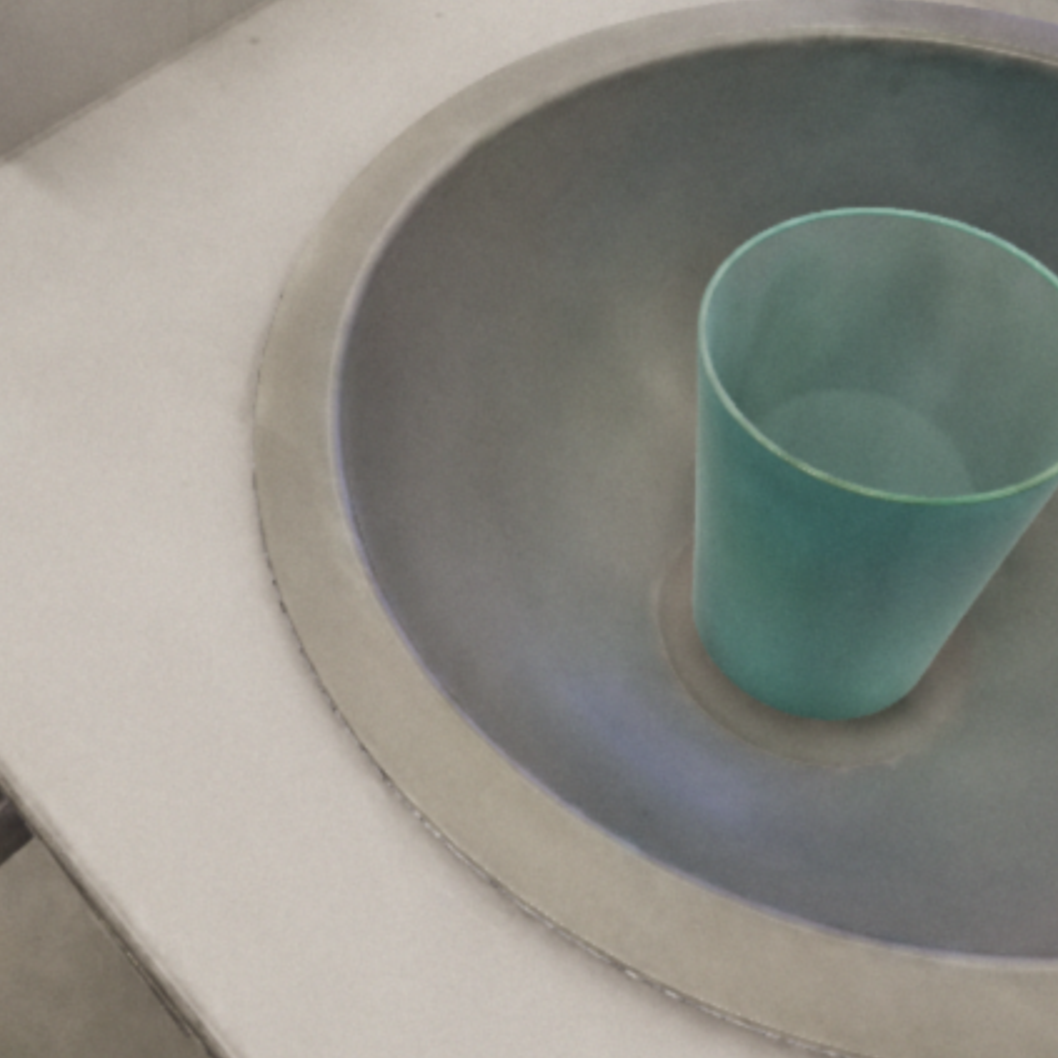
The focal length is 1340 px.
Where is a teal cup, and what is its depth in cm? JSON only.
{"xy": [896, 501], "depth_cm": 15.2}
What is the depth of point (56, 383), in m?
0.18
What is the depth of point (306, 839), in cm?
14.0
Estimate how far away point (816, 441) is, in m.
0.21
